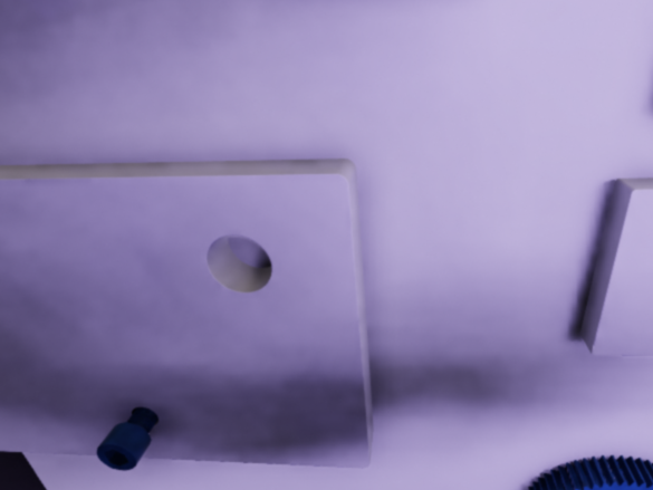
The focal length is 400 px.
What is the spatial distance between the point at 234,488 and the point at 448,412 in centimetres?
10.2

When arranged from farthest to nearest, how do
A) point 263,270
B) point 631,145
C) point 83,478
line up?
point 83,478
point 263,270
point 631,145

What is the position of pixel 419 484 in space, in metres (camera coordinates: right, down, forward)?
(0.040, 0.096, 0.158)

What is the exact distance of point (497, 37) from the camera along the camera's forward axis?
0.084m

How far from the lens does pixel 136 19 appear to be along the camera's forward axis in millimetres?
100

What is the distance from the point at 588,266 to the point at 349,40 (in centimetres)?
8.7

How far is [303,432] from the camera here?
0.135 meters

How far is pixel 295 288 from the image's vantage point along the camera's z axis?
10.9 centimetres

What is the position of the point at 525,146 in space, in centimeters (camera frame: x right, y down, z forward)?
(5.0, -2.4, 9.3)

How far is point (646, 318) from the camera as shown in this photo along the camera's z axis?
9.7 cm

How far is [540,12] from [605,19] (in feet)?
0.046

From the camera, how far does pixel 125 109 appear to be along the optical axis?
0.111 meters

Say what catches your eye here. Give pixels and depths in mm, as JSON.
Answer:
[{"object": "small blue stepped cylinder", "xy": [135, 434], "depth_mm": 134}]

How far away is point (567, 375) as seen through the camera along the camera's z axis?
0.396 feet

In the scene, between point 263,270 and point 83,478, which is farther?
point 83,478

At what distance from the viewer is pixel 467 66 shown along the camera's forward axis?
88 mm

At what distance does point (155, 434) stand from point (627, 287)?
0.156 metres

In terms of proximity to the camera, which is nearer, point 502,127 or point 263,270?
point 502,127
